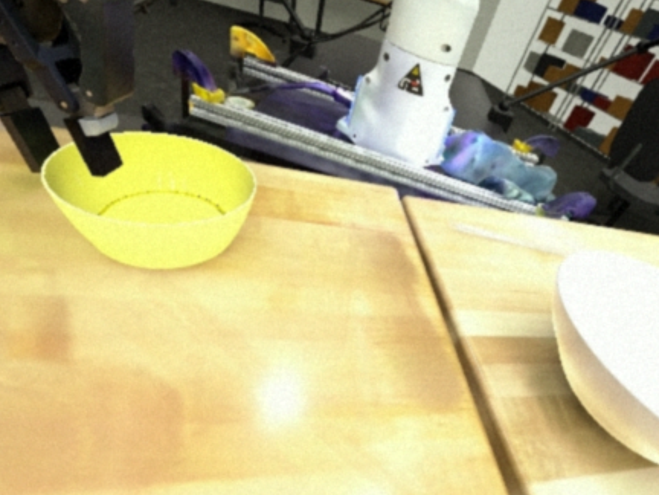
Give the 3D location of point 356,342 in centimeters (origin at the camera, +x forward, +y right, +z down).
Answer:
(24.3, 2.0, 6.4)

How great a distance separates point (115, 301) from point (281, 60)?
28.94 inches

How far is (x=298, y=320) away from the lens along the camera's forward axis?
25.1 cm

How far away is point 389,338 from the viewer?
25.1cm

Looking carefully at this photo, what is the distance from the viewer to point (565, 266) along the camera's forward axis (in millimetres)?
232

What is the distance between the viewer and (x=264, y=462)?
7.04 inches

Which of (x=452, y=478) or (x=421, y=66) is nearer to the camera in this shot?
(x=452, y=478)

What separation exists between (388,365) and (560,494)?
4.78 inches

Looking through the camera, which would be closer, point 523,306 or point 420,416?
point 420,416

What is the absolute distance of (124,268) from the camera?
26.3 centimetres

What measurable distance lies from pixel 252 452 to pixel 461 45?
51.7 centimetres

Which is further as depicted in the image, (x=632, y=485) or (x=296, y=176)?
(x=296, y=176)

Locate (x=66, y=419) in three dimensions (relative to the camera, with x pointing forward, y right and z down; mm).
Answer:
(185, -116, 79)

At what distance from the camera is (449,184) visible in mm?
515

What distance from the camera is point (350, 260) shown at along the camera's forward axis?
0.31m

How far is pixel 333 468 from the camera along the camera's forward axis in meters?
0.18

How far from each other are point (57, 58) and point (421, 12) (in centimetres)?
38.6
